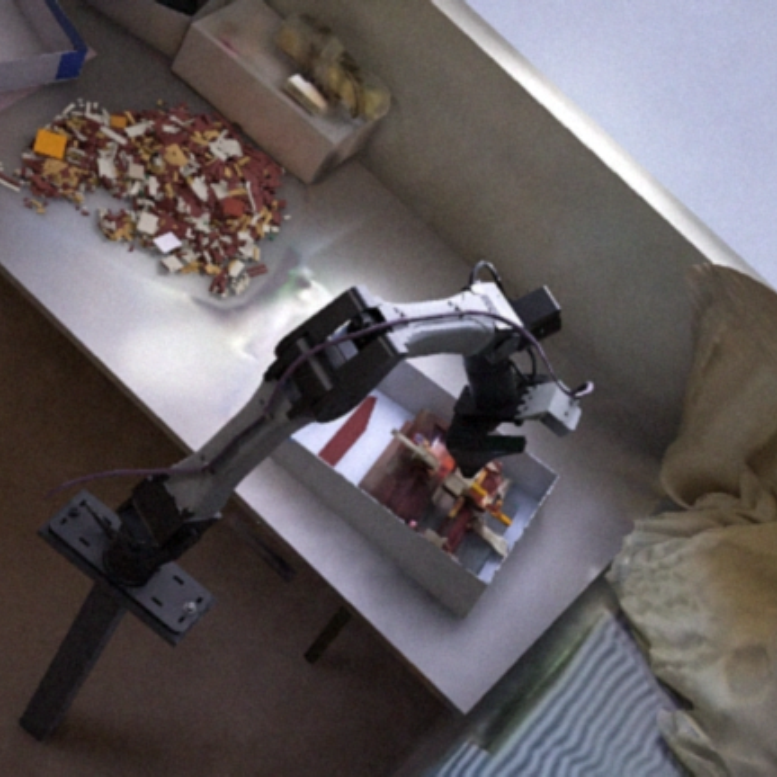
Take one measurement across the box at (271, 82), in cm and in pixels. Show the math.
True size ~ 30.0 cm
Edges: (198, 21), (354, 152)
Size in pixels = sqrt((354 - 198)**2 + (152 - 21)**2) = 204 px
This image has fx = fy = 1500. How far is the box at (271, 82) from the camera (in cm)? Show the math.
Depth = focal length * true size / size in pixels = 1500 * 30.0 / 204 = 220.6 cm
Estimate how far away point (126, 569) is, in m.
1.730
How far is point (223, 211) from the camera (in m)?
2.129
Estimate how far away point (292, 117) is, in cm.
223.6
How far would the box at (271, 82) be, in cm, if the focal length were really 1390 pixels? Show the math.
Depth = focal length * true size / size in pixels = 1390 * 30.0 / 204 = 204.4 cm
